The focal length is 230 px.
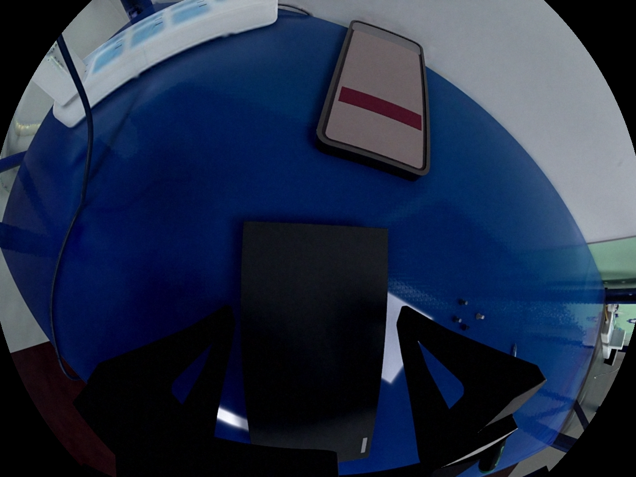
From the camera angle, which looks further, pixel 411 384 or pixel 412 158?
pixel 412 158

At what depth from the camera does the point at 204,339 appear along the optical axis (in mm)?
77

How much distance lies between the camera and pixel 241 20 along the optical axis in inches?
4.88

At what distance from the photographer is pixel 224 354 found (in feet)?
0.311

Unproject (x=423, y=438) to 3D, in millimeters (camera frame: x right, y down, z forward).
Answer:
(45, 87, 63)

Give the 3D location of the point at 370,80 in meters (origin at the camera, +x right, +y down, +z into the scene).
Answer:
(0.038, -0.115, 0.134)

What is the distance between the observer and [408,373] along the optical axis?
0.293 feet

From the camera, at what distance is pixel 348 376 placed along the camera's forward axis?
0.319 feet

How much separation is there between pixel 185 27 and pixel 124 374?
0.737 ft

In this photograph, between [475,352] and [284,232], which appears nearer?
[475,352]

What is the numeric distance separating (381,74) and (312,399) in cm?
21.7

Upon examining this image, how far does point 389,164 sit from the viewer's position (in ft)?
0.413

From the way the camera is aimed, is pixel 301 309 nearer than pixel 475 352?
No

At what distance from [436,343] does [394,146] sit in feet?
0.371

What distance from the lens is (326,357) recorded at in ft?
0.319

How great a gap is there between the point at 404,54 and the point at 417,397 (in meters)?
0.248

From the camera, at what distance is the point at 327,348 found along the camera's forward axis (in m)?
0.098
